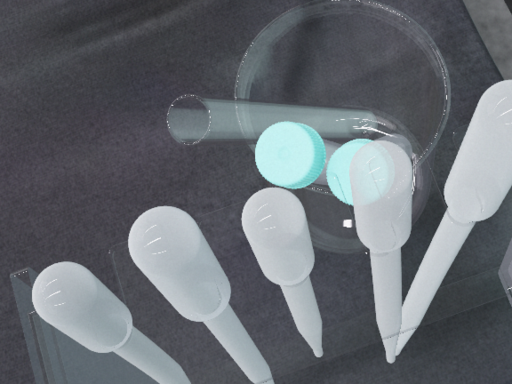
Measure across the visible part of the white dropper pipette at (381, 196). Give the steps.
Physical size: about 1.3 cm
Endpoints: (352, 196), (412, 196)
Apparent size = 412 - 352 = 60 px
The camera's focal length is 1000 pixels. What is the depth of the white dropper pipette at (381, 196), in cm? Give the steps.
Distance = focal length * physical size / apparent size = 1000 * 1.3 / 60 = 21.7 cm
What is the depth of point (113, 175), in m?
0.451
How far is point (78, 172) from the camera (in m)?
0.452
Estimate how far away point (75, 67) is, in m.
0.470
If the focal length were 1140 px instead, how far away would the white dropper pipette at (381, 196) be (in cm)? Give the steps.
Distance = focal length * physical size / apparent size = 1140 * 1.3 / 60 = 24.7 cm
